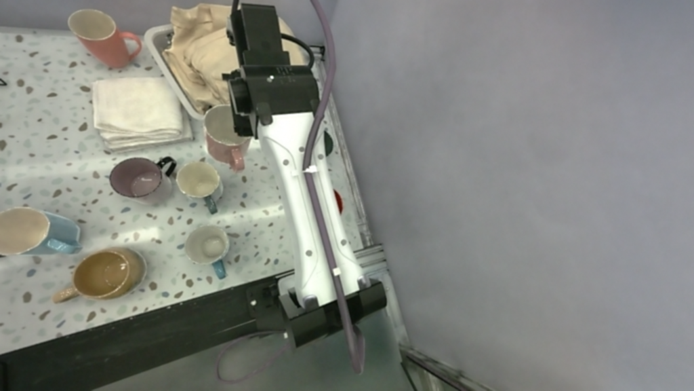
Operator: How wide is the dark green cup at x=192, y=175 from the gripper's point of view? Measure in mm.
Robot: 104
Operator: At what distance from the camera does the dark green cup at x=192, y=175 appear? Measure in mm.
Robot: 582
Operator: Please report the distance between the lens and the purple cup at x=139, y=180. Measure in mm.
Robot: 587
